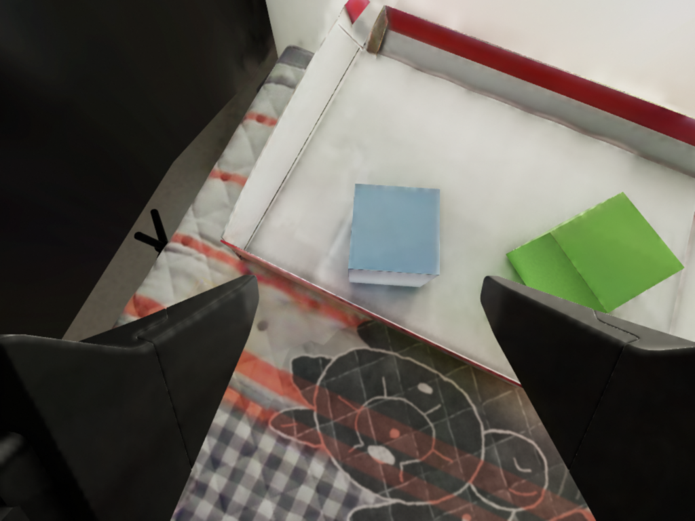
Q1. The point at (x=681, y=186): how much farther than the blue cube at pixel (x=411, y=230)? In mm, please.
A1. 66

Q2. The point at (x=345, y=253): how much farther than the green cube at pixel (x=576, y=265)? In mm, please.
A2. 66

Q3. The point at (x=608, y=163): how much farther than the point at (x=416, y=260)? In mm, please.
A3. 76

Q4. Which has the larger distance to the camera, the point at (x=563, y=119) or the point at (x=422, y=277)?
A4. point at (x=563, y=119)

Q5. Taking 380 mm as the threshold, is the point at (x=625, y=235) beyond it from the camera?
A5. No

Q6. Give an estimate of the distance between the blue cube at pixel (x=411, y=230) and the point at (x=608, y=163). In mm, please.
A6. 216

